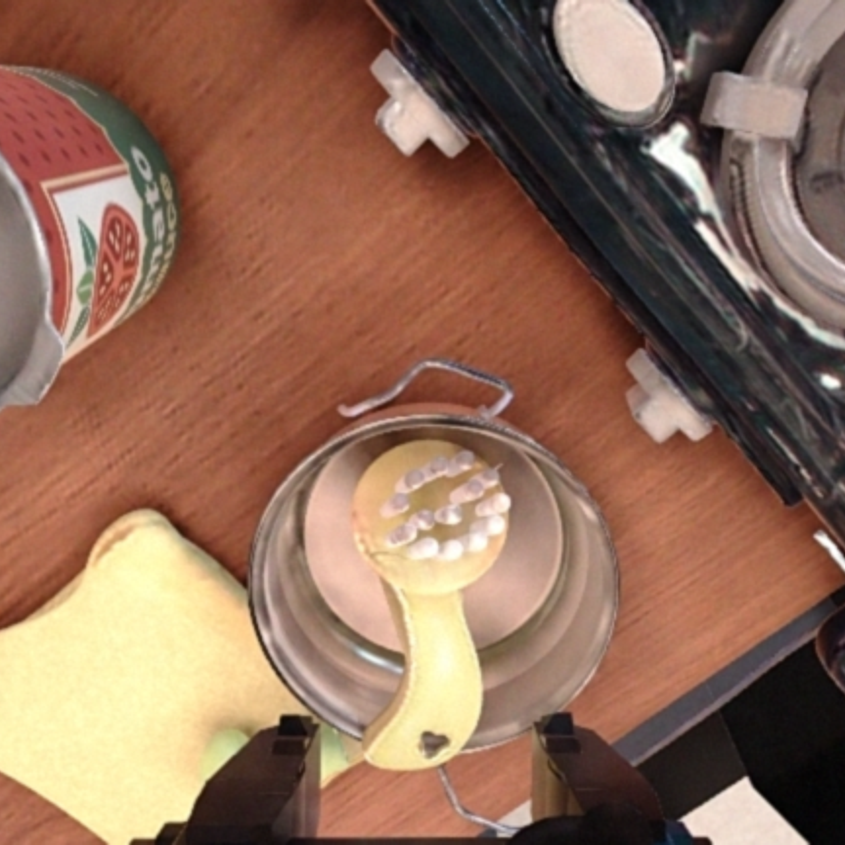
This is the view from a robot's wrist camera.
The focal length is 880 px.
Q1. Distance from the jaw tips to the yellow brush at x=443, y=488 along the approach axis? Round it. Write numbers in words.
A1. four centimetres

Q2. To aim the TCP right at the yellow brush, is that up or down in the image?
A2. up

